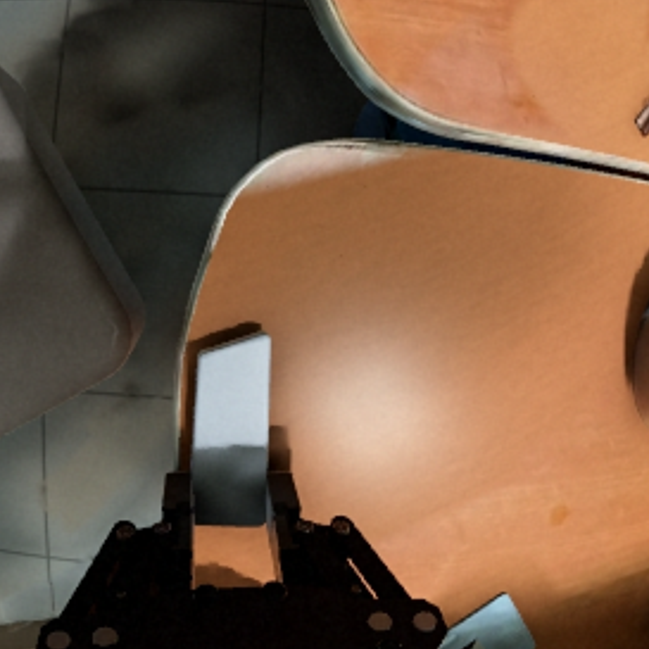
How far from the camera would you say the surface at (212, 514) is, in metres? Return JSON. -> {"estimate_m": 0.169}
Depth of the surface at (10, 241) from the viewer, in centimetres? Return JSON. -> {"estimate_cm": 56.2}
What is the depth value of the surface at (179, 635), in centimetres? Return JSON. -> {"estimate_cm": 10.8}
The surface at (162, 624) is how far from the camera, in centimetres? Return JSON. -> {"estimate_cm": 11.0}
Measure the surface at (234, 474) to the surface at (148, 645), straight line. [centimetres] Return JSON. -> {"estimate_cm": 6.9}
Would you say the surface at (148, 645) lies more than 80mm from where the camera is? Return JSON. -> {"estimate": true}
